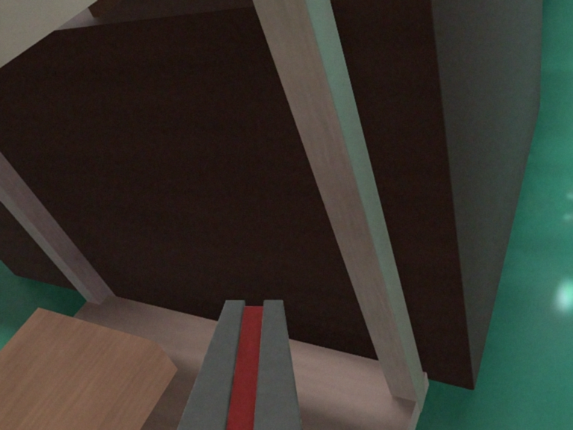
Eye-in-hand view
camera to the point at 286,376 distance pls
(Unit: inches)
4.0 inches

camera to the point at 207,366 distance pls
(Unit: inches)
4.1 inches

camera to the point at 278,334 distance pls
(Unit: inches)
4.5 inches

camera to the point at 293,427 distance pls
(Unit: inches)
3.5 inches

camera to the point at 265,345 distance pls
(Unit: inches)
4.4 inches

camera to the point at 273,373 distance pls
(Unit: inches)
4.0 inches

From this vantage point, how far off is the point at 224,333 (inches)?
4.6 inches

